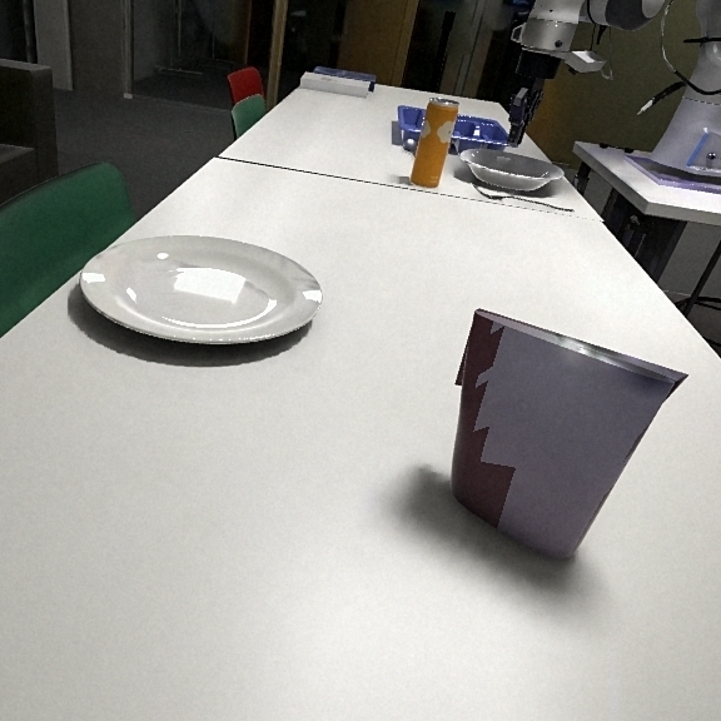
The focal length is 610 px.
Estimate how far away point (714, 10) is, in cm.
131.1
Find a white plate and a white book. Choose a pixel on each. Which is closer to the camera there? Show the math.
White plate: at (538, 172), depth ≈ 133.9 cm
White book: at (357, 88), depth ≈ 208.4 cm
Depths: 133.9 < 208.4
Answer: white plate
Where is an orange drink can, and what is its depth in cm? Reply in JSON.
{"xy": [434, 118], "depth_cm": 112.5}
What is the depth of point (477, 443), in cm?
42.2
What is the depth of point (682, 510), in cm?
47.4
